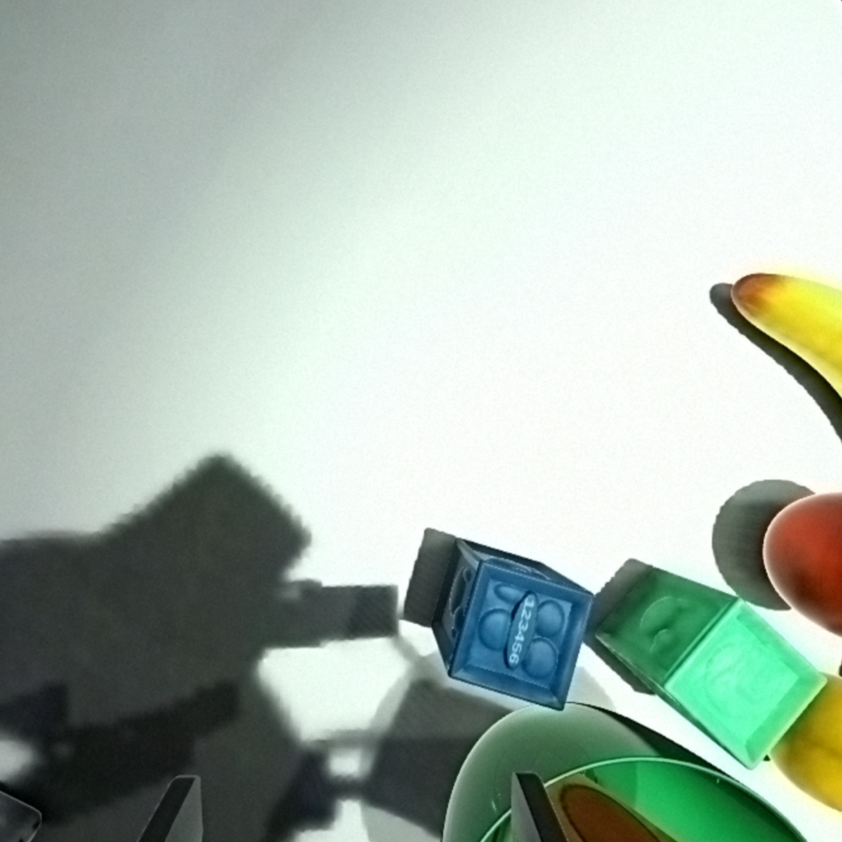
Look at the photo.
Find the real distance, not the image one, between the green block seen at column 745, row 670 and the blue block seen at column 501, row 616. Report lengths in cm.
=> about 11.3 centimeters
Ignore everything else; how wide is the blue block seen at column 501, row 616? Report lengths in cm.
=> about 7.4 centimeters
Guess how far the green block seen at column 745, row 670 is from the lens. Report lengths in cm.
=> about 17.1 centimeters
